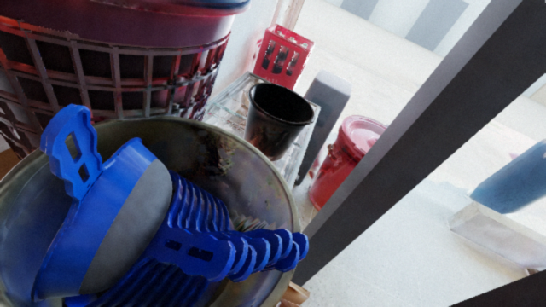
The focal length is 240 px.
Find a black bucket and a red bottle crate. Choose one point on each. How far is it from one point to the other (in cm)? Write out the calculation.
Black bucket: pixel (270, 124), depth ≈ 80.0 cm
Red bottle crate: pixel (277, 67), depth ≈ 148.6 cm
Offset across the image ≈ 43.0 cm
Depth offset = 148.6 - 80.0 = 68.6 cm
Total distance = √(offset across the image² + depth offset²) = √(43.0² + 68.6²) = 81.0 cm
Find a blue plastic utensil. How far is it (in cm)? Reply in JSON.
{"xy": [181, 260], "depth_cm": 17.5}
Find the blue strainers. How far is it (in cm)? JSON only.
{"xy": [98, 240], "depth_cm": 18.4}
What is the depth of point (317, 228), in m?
1.033
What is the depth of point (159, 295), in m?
0.228
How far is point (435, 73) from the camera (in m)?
0.674
